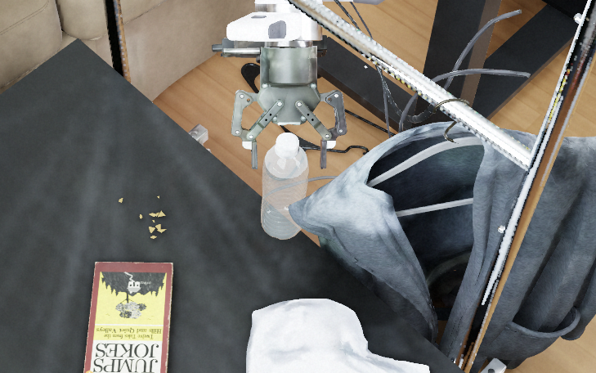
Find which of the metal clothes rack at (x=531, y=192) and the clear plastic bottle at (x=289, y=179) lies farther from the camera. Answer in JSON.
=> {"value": "clear plastic bottle"}
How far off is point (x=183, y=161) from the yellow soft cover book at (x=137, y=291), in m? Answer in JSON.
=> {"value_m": 0.24}
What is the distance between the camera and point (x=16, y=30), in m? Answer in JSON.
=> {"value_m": 1.78}
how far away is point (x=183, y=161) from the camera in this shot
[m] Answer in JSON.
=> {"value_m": 1.63}
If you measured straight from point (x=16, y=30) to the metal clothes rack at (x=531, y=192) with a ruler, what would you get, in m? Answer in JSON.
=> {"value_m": 0.97}
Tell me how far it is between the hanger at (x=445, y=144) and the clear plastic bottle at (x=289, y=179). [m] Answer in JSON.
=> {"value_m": 0.26}
